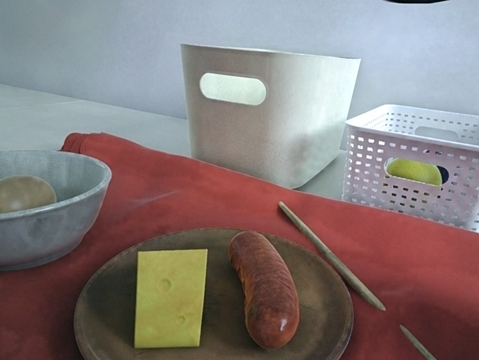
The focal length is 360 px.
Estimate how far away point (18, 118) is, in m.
0.632
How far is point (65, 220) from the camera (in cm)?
22.4
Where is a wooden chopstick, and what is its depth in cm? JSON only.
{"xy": [354, 282], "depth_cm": 24.0}
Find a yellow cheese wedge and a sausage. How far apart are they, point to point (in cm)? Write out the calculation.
Yellow cheese wedge: at (165, 298), depth ≈ 17.2 cm
Sausage: at (276, 302), depth ≈ 17.4 cm
Difference across the image ≈ 5.3 cm
Depth difference = 17.4 - 17.2 = 0.2 cm
Distance = √(difference across the image² + depth difference²) = √(5.3² + 0.2²) = 5.3 cm
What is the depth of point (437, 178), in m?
0.357
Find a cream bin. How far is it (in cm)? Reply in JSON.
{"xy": [256, 136], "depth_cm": 38.2}
